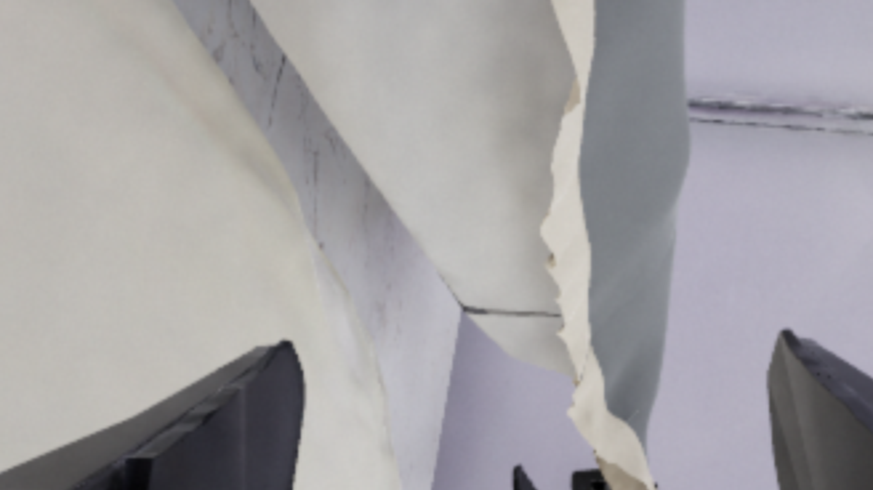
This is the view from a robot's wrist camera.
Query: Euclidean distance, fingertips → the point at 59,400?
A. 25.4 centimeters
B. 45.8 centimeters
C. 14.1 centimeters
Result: A
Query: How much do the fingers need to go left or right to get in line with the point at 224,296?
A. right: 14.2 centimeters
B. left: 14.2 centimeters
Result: B
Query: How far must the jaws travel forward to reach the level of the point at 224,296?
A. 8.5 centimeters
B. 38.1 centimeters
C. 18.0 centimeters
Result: C
